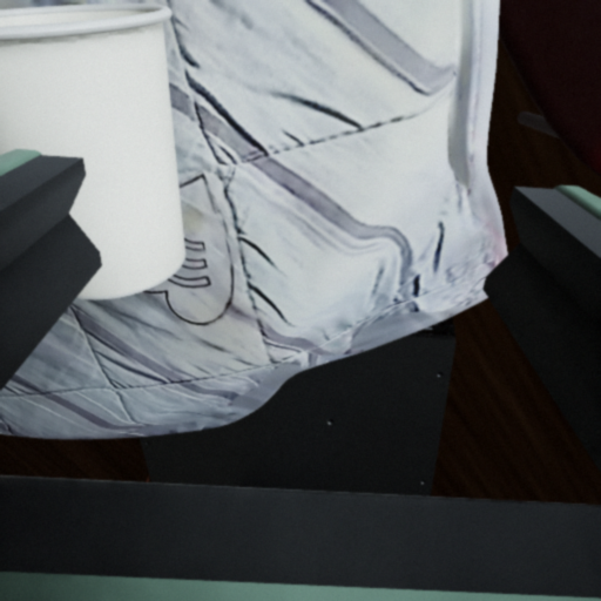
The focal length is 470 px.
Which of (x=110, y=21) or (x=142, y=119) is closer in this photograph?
(x=110, y=21)

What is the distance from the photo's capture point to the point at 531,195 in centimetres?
8.0

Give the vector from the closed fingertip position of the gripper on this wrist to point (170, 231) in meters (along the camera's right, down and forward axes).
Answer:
(-0.046, -0.004, 0.069)

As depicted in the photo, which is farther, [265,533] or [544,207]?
[544,207]

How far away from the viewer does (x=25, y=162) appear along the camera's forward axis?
78 millimetres

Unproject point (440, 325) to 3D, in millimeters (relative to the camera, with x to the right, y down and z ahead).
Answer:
(204, 37, 681)

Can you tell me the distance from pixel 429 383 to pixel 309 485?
31.7 centimetres

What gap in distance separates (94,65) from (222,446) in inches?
30.94

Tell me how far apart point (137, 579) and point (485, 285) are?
0.282 feet

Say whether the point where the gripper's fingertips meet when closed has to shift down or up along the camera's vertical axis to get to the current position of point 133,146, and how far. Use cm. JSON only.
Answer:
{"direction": "up", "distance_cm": 2.5}

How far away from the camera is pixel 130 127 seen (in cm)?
13.7

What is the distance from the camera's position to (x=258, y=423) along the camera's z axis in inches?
30.97

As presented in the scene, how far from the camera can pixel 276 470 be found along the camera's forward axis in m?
0.837

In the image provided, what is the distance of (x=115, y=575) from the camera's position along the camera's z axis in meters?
0.022

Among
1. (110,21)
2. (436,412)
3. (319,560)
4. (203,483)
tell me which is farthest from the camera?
(203,483)

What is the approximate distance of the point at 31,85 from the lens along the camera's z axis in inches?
4.70

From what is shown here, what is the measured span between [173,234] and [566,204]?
0.131 m

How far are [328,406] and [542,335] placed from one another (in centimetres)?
68.4

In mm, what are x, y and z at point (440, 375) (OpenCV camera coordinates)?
(200, 106, 668)

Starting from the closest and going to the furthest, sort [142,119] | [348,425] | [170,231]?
[142,119] < [170,231] < [348,425]

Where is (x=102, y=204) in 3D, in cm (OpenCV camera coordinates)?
(-6.1, -3.0, 14.4)

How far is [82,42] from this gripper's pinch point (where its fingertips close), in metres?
0.072

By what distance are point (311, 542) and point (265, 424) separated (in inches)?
31.01

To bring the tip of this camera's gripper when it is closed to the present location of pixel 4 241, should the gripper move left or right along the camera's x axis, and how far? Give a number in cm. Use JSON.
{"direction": "left", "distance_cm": 3.9}

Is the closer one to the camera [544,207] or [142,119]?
[544,207]

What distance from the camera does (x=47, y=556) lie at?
0.023 meters

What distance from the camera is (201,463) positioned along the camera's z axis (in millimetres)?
869
